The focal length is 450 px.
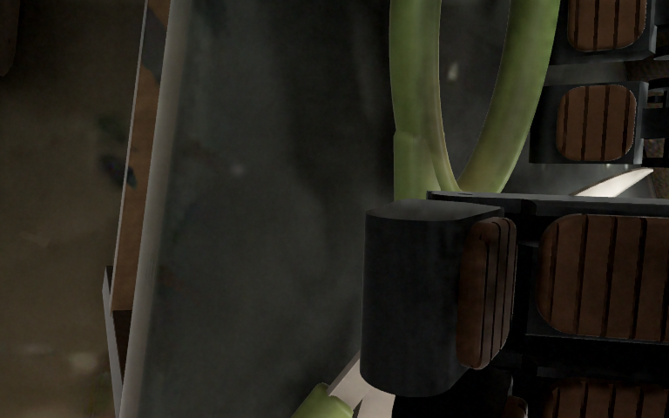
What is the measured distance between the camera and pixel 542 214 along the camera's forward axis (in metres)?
0.07

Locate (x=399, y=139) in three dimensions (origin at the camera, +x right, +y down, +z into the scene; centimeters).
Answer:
(1.4, -1.5, 9.9)

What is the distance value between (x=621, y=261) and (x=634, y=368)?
0.058 ft

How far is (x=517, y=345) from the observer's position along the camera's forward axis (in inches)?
2.86

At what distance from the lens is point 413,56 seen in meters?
0.09

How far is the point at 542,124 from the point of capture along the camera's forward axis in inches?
4.46

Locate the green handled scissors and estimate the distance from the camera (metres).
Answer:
[417,54], 0.089 metres

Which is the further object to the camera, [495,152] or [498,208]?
[495,152]

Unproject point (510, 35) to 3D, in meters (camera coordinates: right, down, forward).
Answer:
(0.043, -0.043, 0.109)

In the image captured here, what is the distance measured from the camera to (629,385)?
6.4 centimetres

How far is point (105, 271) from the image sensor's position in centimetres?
82.4

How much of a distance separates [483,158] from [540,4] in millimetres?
37

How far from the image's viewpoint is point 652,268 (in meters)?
0.06

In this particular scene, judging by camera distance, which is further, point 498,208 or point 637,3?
point 637,3

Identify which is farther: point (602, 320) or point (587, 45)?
point (587, 45)

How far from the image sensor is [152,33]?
24.03 inches
